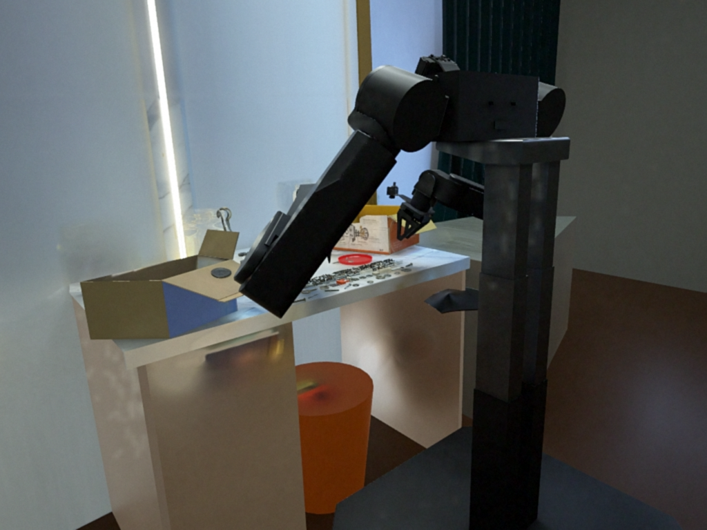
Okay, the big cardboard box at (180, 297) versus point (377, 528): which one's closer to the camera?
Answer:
The big cardboard box at (180, 297).
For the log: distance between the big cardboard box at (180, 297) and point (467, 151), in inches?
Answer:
24.0 in.
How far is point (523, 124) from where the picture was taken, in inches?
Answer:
38.0 in.
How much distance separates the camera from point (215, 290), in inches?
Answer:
36.4 in.
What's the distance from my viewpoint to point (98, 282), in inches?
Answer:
36.2 in.
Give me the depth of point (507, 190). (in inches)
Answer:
33.7 in.
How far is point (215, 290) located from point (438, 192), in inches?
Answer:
24.9 in.
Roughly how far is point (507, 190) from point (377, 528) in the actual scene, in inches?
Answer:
31.2 in.
